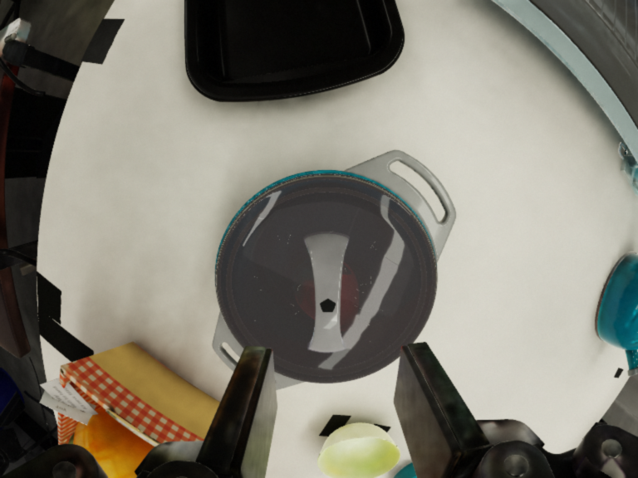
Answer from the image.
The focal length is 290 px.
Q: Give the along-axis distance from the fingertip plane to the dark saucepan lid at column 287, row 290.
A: Estimated 59 millimetres.
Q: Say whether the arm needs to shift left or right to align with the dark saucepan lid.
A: Left, as far as I can tell.
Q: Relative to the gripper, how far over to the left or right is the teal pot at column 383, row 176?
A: It comes to 24 millimetres right.
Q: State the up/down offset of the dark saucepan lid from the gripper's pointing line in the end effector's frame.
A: Should be 2 millimetres up.
